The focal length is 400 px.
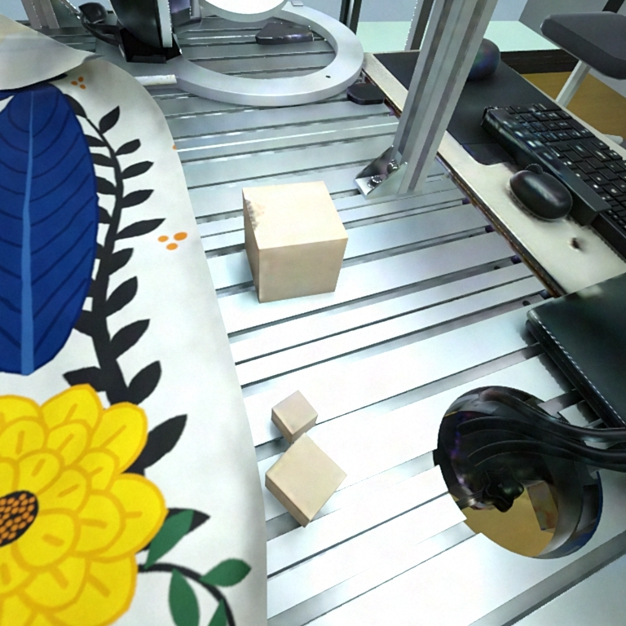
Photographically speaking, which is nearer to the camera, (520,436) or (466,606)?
(466,606)

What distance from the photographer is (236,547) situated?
200 millimetres

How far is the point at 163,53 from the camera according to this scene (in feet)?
1.467

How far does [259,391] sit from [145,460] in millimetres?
78

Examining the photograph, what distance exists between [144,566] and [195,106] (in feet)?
1.389

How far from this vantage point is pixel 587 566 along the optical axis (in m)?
0.223

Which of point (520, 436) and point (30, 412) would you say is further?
point (520, 436)

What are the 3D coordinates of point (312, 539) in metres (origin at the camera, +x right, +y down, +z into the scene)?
(0.000, 0.119, 0.208)

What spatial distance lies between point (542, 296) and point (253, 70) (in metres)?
0.420

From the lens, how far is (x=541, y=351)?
0.304 meters

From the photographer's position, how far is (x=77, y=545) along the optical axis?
0.191 m

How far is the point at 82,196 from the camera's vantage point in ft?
1.088

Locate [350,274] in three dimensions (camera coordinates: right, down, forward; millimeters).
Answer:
(30, -31, 316)

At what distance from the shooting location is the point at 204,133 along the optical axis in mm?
403

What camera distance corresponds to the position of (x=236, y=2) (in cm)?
39.1

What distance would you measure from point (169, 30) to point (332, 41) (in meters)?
0.239

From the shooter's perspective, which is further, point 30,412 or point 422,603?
point 30,412
